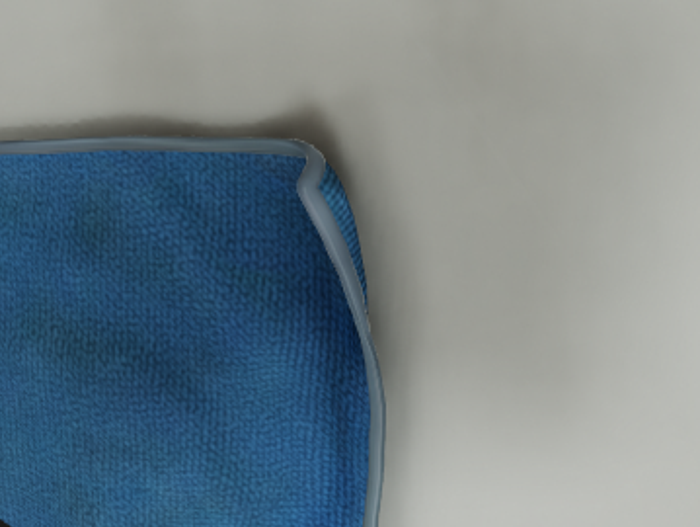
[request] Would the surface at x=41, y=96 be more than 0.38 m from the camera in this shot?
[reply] no
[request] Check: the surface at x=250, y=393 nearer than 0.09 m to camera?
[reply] no
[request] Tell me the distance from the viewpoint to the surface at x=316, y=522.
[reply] 0.167 m
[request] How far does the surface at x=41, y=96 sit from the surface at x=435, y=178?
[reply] 0.103 m
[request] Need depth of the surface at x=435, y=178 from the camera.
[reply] 0.161 m
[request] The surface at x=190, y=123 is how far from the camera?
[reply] 0.164 m
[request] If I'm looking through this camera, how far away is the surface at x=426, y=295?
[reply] 0.164 m
